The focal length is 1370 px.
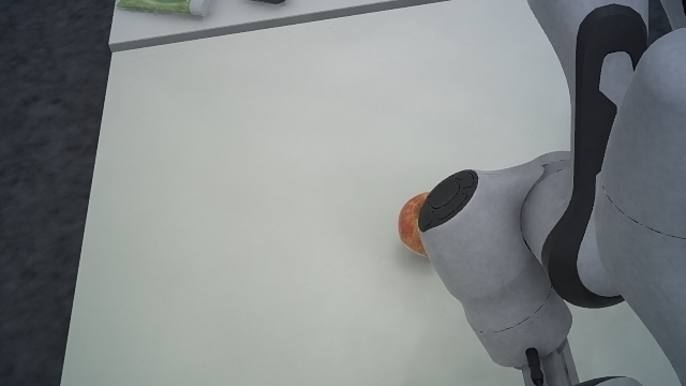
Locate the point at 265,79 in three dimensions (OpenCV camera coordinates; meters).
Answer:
(-0.112, -0.163, 1.973)

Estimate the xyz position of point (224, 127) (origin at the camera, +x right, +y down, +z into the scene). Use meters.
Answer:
(-0.165, -0.092, 1.909)

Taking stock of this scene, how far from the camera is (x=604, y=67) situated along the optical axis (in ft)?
3.64

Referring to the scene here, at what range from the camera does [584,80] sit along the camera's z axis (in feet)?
3.65

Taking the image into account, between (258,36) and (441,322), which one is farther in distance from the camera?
(258,36)

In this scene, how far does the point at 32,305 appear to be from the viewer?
2825 millimetres

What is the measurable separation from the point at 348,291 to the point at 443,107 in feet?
1.14

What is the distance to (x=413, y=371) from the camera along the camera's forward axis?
153.4 centimetres

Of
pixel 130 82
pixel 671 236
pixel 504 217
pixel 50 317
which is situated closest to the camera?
pixel 671 236

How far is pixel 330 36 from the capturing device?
202.3 cm

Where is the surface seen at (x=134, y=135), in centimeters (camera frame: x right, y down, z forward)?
(-29.4, -8.1, 192.9)

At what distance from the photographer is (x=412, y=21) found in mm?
2017

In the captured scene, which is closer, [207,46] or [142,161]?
[142,161]

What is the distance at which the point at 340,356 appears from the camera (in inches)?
61.74

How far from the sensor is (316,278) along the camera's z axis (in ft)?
5.46

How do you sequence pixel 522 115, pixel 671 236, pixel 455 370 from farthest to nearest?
pixel 522 115
pixel 455 370
pixel 671 236

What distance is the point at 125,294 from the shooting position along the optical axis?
1699mm

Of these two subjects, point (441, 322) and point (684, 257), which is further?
point (441, 322)

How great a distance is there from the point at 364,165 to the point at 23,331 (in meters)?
1.23

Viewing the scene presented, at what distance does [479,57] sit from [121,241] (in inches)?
22.25

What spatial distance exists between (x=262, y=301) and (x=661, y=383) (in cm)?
48.2

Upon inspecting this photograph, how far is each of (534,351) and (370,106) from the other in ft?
2.30

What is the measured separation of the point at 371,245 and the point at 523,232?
47.4 centimetres
